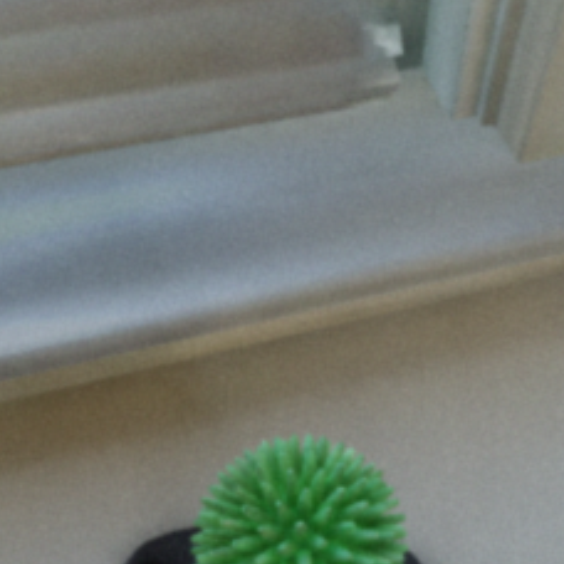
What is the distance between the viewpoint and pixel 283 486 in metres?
0.13

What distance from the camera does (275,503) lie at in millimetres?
124

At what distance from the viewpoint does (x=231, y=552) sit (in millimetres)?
122

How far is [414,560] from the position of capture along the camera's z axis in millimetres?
225

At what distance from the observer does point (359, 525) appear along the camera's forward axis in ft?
0.41

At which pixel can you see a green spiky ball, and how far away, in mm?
[315, 528], 122 mm
